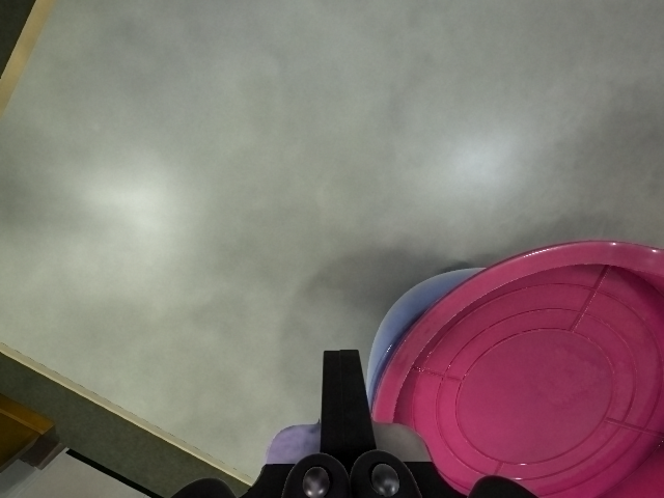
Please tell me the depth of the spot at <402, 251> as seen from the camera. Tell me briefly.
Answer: In camera coordinates, the spot at <402, 251> has a depth of 0.192 m.
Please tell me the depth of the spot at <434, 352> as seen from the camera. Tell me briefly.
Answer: In camera coordinates, the spot at <434, 352> has a depth of 0.124 m.
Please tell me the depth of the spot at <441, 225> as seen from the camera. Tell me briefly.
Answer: In camera coordinates, the spot at <441, 225> has a depth of 0.189 m.
